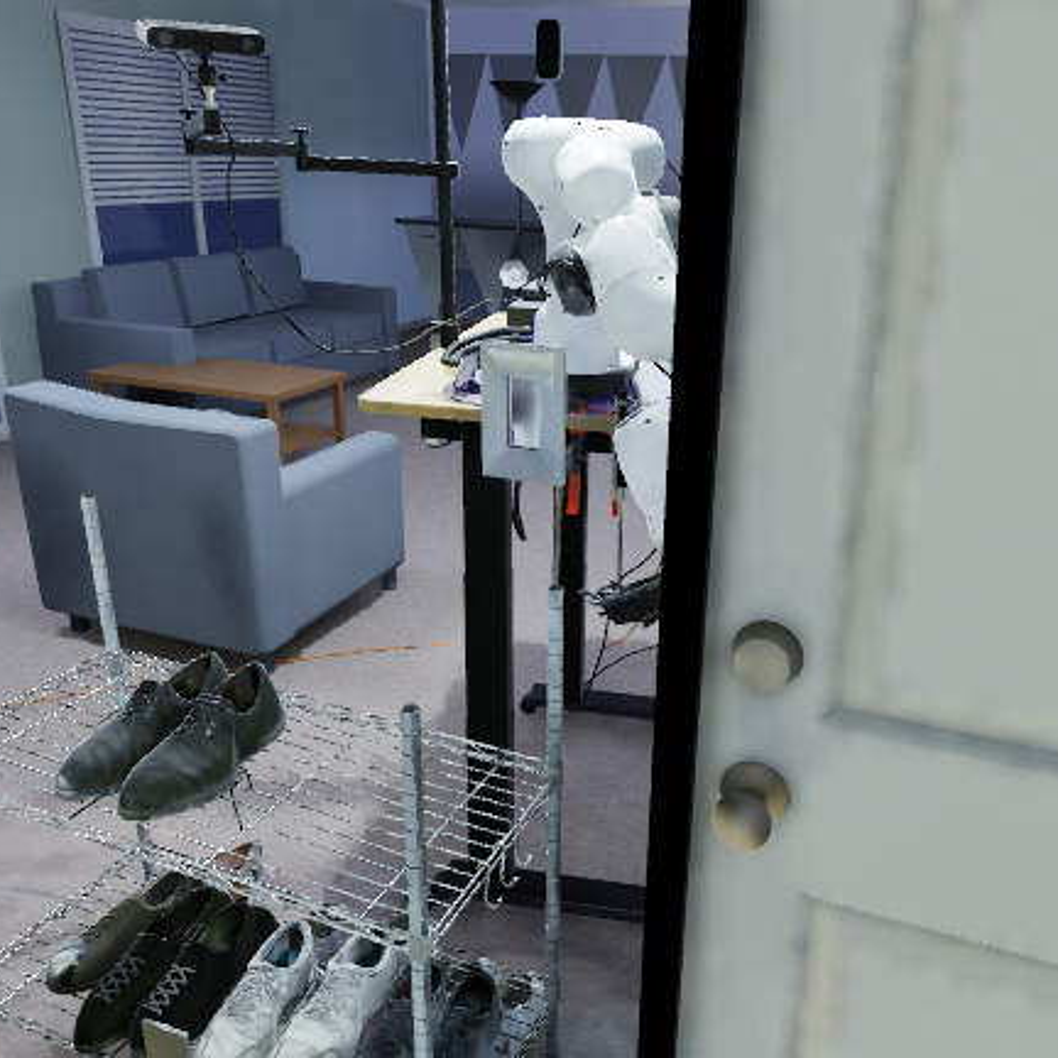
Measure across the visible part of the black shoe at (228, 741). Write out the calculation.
True span ≈ 26.2 cm
Opposite edges: (165, 817), (274, 687)
Span in pixels = sqrt((274 - 165)^2 + (817 - 687)^2) = 170 px
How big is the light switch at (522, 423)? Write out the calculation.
True span ≈ 12.3 cm
Opposite edges: (521, 479), (524, 343)
Span in pixels = sqrt((524 - 521)^2 + (479 - 343)^2) = 136 px
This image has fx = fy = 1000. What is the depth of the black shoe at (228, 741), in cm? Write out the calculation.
Depth = focal length * true span / span in pixels = 1000 * 26.2 / 170 = 154.1 cm
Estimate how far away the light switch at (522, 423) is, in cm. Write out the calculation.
Depth = focal length * true span / span in pixels = 1000 * 12.3 / 136 = 90.4 cm
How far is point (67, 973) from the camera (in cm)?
161.0
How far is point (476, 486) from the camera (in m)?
1.72
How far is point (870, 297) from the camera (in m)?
0.74
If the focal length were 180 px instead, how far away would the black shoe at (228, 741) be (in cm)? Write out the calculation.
Depth = focal length * true span / span in pixels = 180 * 26.2 / 170 = 27.7 cm
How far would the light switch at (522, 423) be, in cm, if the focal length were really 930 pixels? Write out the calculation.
Depth = focal length * true span / span in pixels = 930 * 12.3 / 136 = 84.1 cm
